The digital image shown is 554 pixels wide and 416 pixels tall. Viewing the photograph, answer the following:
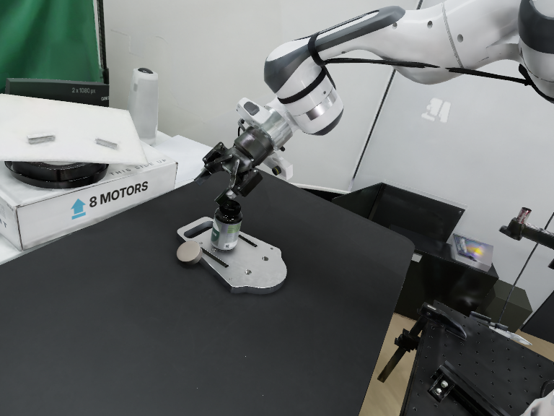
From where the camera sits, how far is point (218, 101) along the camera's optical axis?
2017 millimetres

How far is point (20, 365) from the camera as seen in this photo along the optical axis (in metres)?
0.522

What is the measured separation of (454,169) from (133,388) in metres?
1.741

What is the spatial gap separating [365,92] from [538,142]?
82.7 cm

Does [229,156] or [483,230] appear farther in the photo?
[483,230]

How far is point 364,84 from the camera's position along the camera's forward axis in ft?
5.704

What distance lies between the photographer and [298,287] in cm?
81.0

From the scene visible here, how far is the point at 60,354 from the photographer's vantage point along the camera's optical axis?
1.802ft

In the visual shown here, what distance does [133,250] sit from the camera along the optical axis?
78.6 centimetres

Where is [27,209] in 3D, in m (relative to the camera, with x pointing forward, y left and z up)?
(0.710, 0.509, -0.004)

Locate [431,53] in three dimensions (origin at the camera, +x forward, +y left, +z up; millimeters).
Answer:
(505, -224, 224)

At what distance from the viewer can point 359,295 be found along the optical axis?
0.836 metres

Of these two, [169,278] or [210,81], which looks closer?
[169,278]

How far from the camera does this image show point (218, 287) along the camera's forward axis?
749 mm

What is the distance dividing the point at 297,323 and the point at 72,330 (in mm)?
409

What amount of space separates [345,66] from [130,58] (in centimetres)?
127.0

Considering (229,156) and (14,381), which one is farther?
(229,156)
